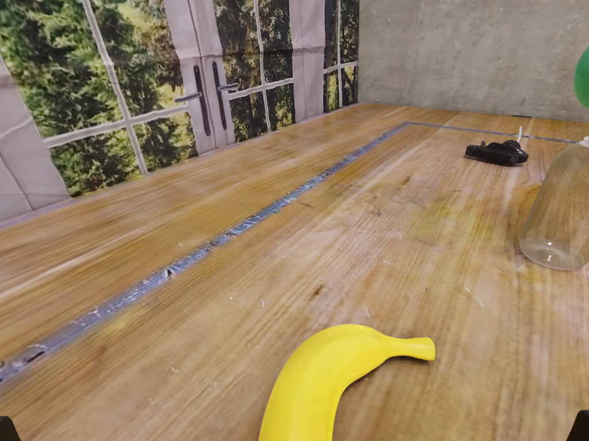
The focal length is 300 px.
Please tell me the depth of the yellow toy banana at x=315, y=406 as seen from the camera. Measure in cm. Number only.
15.6
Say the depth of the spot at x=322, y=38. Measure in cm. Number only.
83.2
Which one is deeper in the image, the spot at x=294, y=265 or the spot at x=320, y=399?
spot at x=294, y=265
